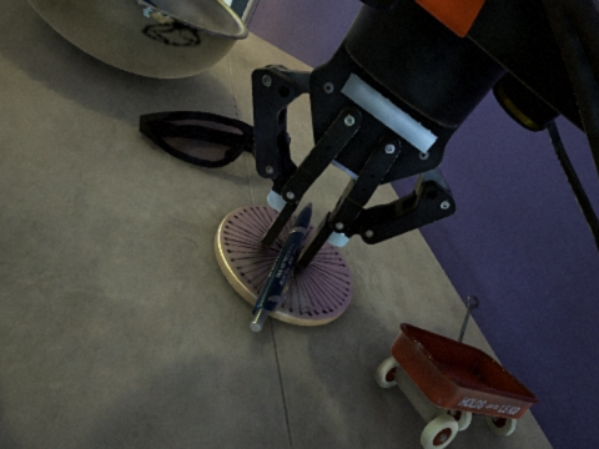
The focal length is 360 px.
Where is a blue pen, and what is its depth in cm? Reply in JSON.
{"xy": [280, 271], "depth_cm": 21.7}
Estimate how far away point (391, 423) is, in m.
0.206
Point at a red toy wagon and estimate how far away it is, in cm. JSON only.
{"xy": [456, 384], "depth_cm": 17.1}
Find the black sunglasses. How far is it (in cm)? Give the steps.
Location: (187, 136)
Opposite edges: (197, 111), (197, 165)
Size in pixels = 165 − 111 = 54 px
True size ≈ 4.0 cm
Depth = focal length × true size / size in pixels = 360 × 4.0 / 54 = 26.7 cm
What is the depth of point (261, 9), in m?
1.274
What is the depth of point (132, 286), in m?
0.179
